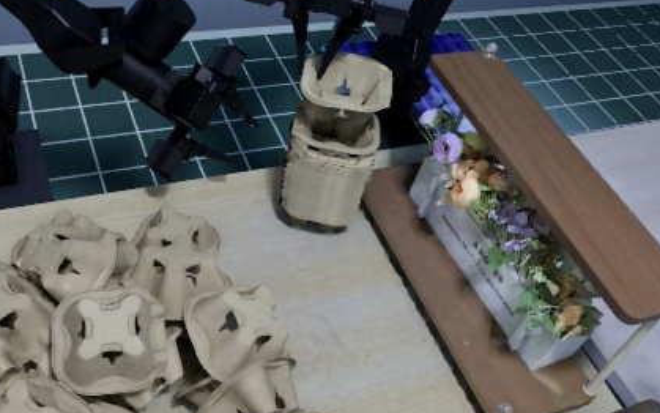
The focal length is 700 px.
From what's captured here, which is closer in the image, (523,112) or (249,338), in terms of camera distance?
(249,338)

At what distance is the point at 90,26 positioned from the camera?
30.50 inches

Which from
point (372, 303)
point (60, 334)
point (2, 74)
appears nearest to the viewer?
point (60, 334)

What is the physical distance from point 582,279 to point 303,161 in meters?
0.349

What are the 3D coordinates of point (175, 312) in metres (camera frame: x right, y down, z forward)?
(-0.162, 0.111, 0.722)

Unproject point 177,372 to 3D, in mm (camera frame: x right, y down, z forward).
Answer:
(-161, 174, 724)

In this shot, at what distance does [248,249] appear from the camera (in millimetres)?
920

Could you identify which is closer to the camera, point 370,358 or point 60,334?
point 60,334

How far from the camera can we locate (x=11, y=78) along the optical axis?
82.8 cm

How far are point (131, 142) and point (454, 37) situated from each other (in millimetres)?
975

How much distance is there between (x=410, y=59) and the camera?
1.016m

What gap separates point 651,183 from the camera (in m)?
1.202

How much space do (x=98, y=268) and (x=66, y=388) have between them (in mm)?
152

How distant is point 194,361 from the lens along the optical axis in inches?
31.40

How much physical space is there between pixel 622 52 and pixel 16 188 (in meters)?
1.819

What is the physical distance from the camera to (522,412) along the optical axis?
0.808 meters

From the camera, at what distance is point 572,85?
194.3 cm

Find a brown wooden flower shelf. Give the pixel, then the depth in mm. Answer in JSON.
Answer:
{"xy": [542, 172], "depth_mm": 775}
